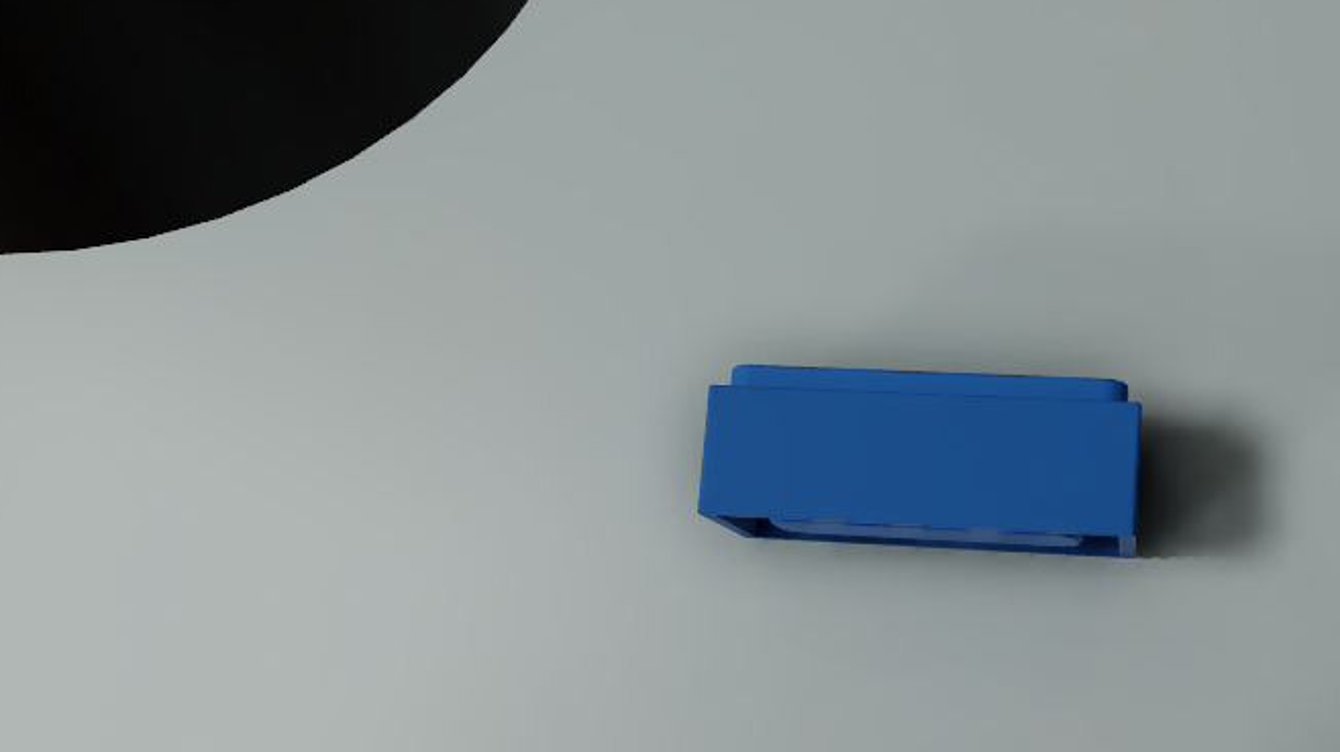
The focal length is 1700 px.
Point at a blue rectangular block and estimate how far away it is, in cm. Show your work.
Position in the image: (794, 475)
Endpoints: (703, 446), (1139, 469)
Apparent size = √((1139 - 703)² + (469 - 446)²) = 437 px
Actual size ≈ 3.2 cm
Distance = focal length · actual size / apparent size = 1700 · 3.2 / 437 = 12.4 cm
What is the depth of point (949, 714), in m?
0.135
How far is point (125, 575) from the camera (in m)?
0.146
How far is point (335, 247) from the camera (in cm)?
14.8
